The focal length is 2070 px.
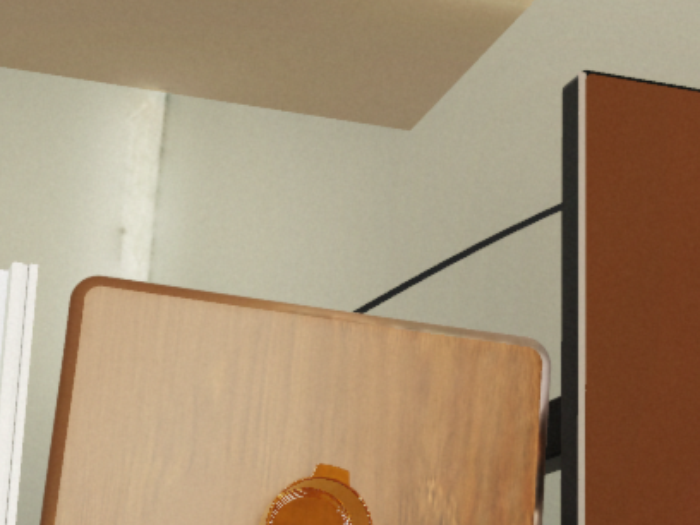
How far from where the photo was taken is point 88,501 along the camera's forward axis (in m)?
1.563

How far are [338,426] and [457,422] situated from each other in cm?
9.8

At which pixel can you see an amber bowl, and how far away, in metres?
[301, 524], 1.599 metres

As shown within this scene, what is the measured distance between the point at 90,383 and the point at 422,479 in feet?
0.895

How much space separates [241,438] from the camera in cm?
160.4

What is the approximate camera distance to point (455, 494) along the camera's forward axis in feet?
5.378

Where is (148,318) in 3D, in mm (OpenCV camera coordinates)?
(-156, 43, 1605)

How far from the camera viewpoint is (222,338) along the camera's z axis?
1.617 meters

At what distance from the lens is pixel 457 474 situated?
1.643 meters

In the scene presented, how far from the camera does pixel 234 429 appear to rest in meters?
1.604

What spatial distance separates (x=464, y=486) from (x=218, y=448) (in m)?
0.200

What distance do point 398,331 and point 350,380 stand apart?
5.7 centimetres

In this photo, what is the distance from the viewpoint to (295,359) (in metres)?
1.629

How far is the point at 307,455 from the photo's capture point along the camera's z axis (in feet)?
5.298

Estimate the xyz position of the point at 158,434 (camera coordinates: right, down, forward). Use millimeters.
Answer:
(-146, 132, 1588)
